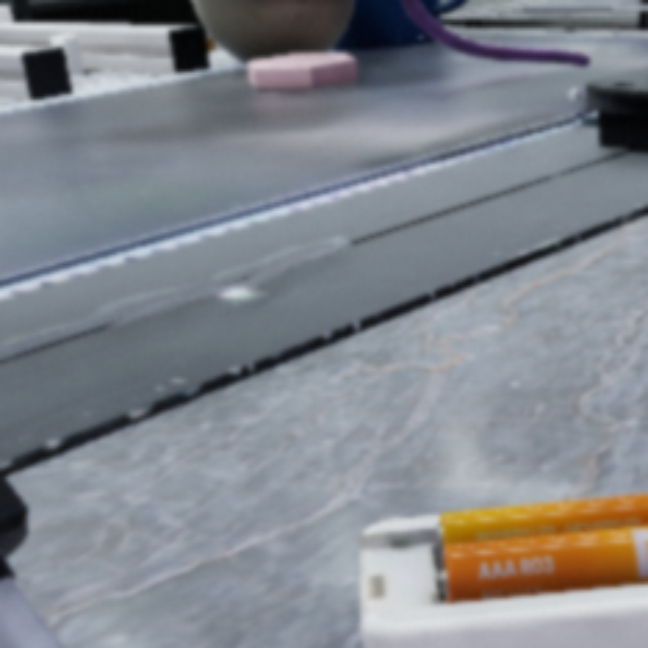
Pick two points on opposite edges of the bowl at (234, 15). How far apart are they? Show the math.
Real size ≈ 9.9 cm
Edge pixels: (202, 23), (351, 14)
Apparent size = sqrt((351 - 202)^2 + (23 - 14)^2) = 149 px
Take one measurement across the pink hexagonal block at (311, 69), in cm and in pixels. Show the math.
Real size ≈ 6.5 cm
Edge pixels: (249, 74), (356, 67)
Apparent size = sqrt((356 - 249)^2 + (74 - 67)^2) = 107 px
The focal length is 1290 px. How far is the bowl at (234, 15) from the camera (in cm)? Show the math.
Distance from the camera = focal length * real size / apparent size = 1290 * 9.9 / 149 = 85.7 cm
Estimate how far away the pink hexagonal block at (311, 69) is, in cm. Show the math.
Distance from the camera = focal length * real size / apparent size = 1290 * 6.5 / 107 = 78.4 cm
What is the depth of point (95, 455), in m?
0.289
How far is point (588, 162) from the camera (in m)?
0.536
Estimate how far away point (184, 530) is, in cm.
25.2
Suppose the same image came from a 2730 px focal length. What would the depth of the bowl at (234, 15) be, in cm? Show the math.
Distance from the camera = focal length * real size / apparent size = 2730 * 9.9 / 149 = 181.4 cm
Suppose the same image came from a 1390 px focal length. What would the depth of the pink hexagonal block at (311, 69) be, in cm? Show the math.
Distance from the camera = focal length * real size / apparent size = 1390 * 6.5 / 107 = 84.4 cm
